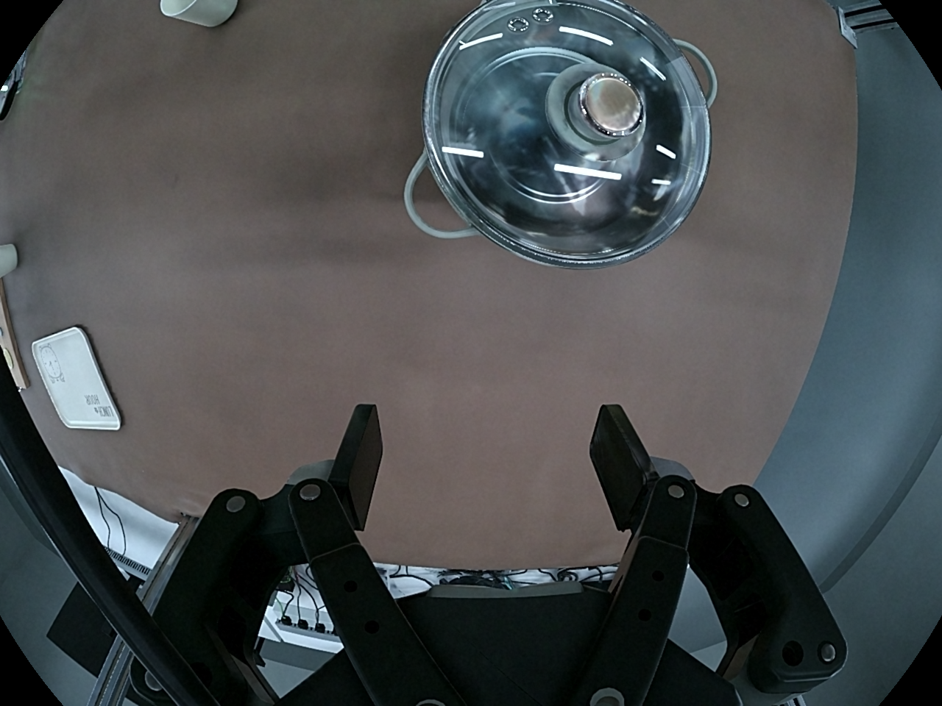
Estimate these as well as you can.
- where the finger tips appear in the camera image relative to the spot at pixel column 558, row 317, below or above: below
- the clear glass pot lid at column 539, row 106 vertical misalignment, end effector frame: 13.2 centimetres up
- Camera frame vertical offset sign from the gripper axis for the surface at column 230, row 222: up
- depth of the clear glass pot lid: 20.7 centimetres
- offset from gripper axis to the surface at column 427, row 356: 5.8 centimetres to the left, 13.1 centimetres down
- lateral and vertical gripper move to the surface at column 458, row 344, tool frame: 2.1 centimetres to the left, 11.5 centimetres down
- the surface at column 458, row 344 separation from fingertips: 32.3 centimetres
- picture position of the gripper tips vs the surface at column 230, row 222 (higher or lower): lower
